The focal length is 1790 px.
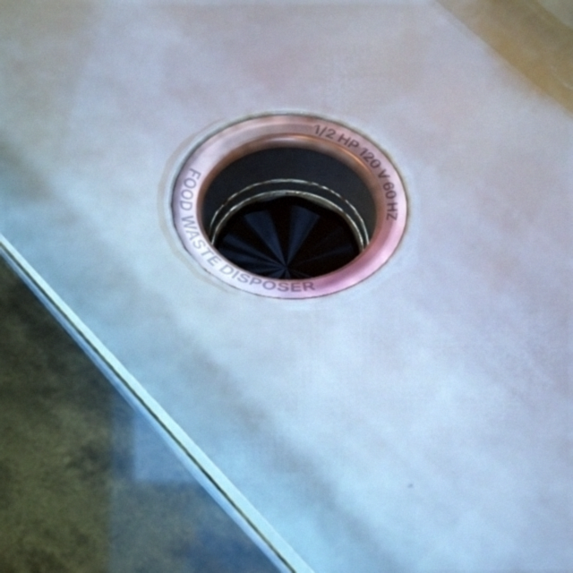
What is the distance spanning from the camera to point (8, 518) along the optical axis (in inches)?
20.05

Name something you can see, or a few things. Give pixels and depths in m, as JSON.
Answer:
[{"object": "sink drain", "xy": [337, 176], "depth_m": 0.912}]

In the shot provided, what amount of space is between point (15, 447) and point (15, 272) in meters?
0.06

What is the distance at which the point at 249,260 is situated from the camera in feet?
3.00

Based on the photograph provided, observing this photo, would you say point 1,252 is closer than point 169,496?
No

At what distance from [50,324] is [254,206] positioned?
1.264 ft

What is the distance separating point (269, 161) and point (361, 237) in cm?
6.1

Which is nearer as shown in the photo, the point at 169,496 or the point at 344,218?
the point at 169,496

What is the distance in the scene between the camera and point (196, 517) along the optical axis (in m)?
0.51

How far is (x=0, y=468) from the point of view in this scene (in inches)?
20.43

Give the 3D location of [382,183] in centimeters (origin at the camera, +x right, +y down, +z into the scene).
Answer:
(4.7, -5.0, 88.3)

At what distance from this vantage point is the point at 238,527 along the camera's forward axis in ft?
1.67

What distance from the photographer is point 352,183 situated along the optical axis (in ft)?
2.97

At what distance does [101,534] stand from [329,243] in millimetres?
430

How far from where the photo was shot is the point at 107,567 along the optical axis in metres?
0.50

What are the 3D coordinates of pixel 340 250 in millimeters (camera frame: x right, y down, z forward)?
(28, -19, 919)

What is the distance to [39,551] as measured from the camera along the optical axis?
503mm

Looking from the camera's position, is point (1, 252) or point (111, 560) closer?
point (111, 560)
